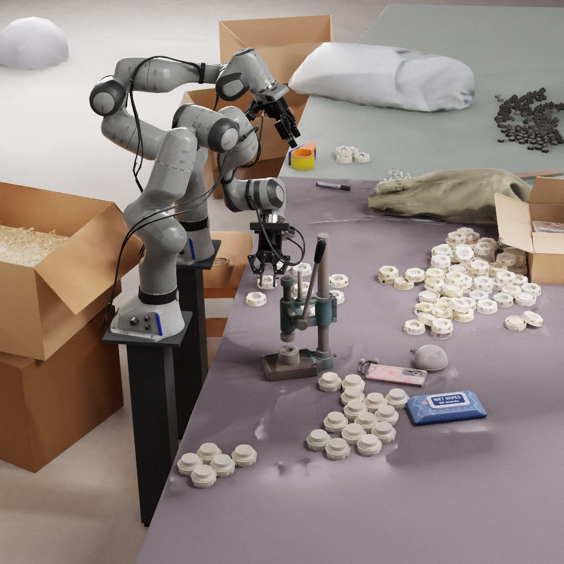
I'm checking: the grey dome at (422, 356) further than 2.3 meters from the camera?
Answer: yes
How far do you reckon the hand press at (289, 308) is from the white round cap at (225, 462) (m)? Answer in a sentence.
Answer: The actual distance between the hand press at (289, 308) and the white round cap at (225, 462) is close to 0.53 meters.
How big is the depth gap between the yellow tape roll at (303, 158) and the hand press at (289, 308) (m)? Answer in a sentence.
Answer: The difference in camera distance, the yellow tape roll at (303, 158) minus the hand press at (289, 308), is 1.39 meters.
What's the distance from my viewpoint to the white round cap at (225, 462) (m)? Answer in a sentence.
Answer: The camera depth at the white round cap at (225, 462) is 3.37 meters.
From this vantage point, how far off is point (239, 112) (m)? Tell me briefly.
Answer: The camera depth at point (239, 112) is 3.90 meters.
